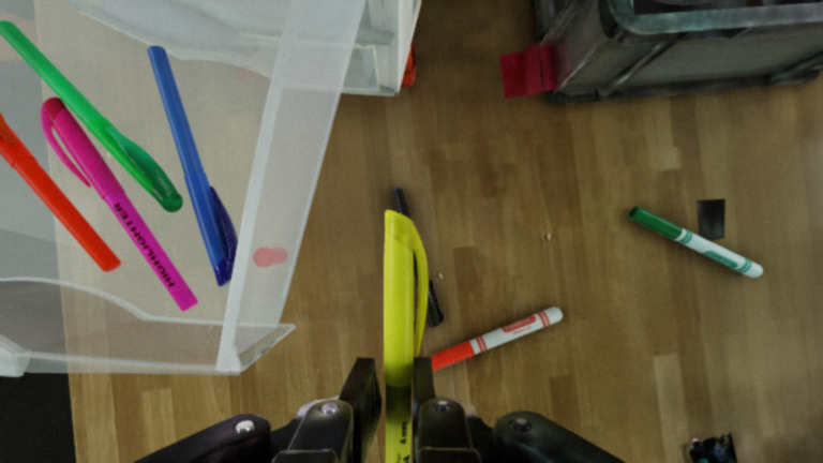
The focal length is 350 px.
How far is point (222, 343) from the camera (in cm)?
13.3
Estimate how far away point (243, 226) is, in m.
0.134
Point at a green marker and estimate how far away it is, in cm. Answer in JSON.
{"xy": [74, 101], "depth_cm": 19.0}
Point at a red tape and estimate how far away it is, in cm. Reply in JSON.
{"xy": [512, 64], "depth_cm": 35.4}
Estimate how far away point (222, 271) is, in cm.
18.9
